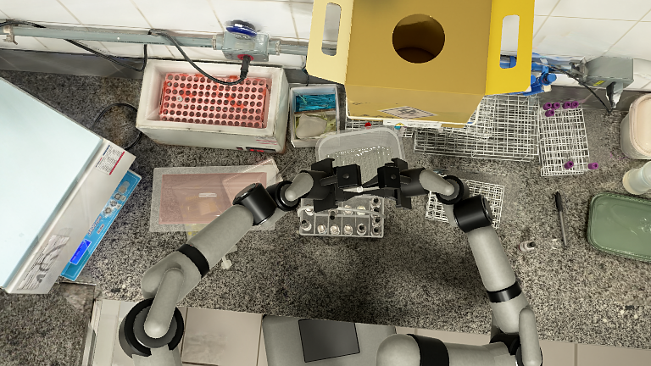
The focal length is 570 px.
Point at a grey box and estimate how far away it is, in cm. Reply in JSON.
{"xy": [585, 72], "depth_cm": 115.8}
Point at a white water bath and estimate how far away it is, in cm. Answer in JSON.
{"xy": [150, 120], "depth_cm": 134.0}
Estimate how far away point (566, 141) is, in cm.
144.2
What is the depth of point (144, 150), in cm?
150.1
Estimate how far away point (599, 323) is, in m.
1.36
